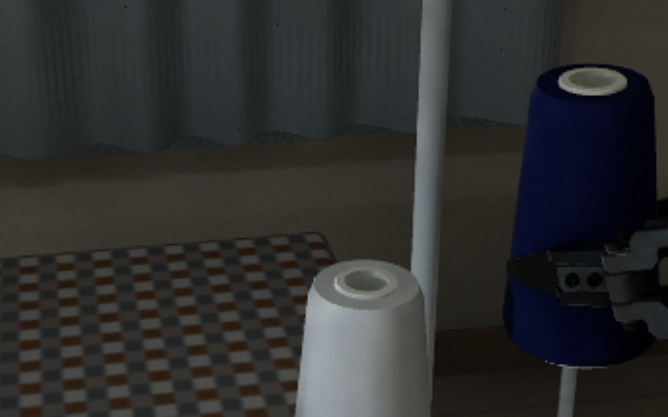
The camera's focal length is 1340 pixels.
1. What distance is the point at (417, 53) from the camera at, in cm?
199 cm from the camera.
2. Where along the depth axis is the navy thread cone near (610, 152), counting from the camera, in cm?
The depth is 47 cm.
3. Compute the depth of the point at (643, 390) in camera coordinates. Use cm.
The point at (643, 390) sits about 232 cm away.
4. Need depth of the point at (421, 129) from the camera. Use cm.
The point at (421, 129) sits about 55 cm away.
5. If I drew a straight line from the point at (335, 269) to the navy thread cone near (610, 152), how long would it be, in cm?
They're about 11 cm apart.
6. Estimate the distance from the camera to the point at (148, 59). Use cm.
Somewhere near 191 cm.
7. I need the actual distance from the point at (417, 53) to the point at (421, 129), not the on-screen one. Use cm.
Around 146 cm.
